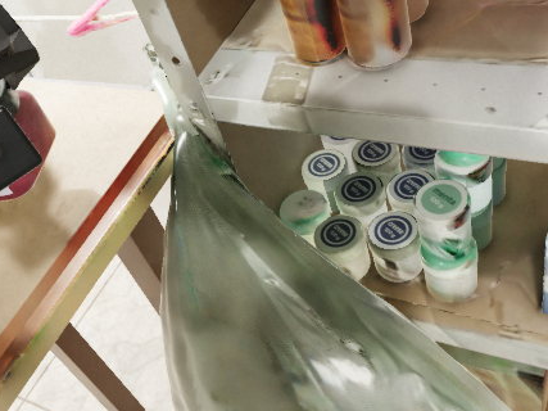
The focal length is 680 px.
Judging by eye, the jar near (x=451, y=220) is 65.3 centimetres from the camera.
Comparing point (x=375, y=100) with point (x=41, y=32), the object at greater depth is point (x=41, y=32).
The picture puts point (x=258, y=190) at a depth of 75.7 centimetres.
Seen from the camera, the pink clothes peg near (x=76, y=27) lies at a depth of 70.5 centimetres.
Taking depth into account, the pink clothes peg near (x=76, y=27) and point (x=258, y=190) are 25.7 centimetres apart.
